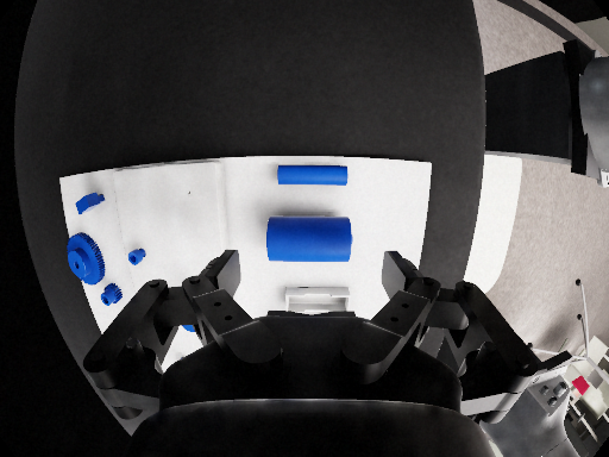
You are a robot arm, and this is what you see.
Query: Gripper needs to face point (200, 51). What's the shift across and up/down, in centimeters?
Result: Left by 9.3 centimeters, up by 15.7 centimeters.
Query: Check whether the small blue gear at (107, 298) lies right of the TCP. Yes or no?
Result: No.
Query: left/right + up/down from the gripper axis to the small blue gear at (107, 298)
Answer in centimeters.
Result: Left by 21.6 centimeters, down by 6.8 centimeters.
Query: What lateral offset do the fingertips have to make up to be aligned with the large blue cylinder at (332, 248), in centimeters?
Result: Right by 1.4 centimeters.
